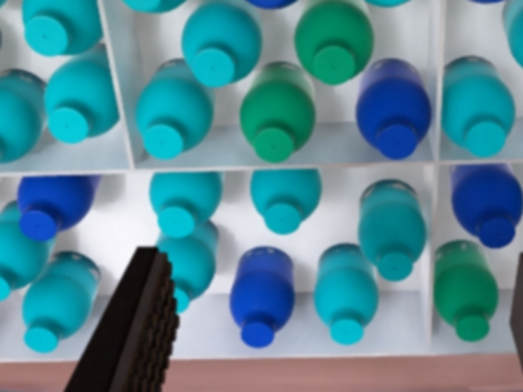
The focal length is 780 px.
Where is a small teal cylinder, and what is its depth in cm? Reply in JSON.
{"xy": [221, 44], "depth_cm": 23.2}
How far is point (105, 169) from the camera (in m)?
0.261
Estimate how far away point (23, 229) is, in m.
0.261
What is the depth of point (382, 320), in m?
0.315
